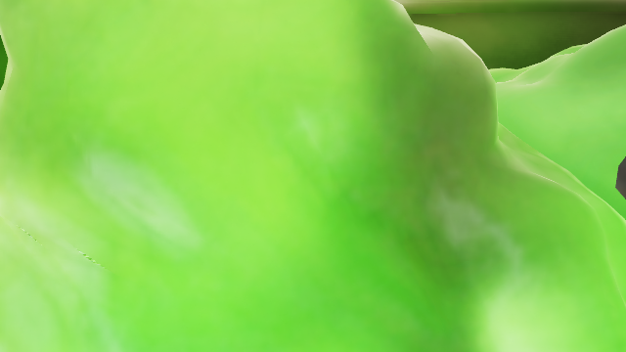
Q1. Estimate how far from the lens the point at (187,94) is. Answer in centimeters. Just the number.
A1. 10.4

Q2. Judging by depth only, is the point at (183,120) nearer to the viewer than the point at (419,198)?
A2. Yes

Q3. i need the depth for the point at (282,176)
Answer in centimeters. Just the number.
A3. 11.0

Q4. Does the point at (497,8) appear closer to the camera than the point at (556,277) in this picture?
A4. No

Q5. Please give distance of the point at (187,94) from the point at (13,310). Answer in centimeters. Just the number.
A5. 4.1

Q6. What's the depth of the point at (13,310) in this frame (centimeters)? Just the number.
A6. 10.9

